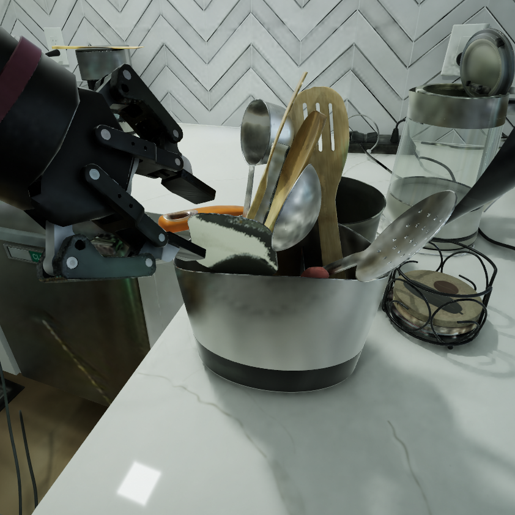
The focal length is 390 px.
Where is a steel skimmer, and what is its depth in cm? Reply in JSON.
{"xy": [373, 269], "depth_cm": 27.3}
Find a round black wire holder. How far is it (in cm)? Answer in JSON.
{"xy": [476, 333], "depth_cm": 44.4}
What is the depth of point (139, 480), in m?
0.333
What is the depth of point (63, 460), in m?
1.257
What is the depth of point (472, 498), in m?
0.315
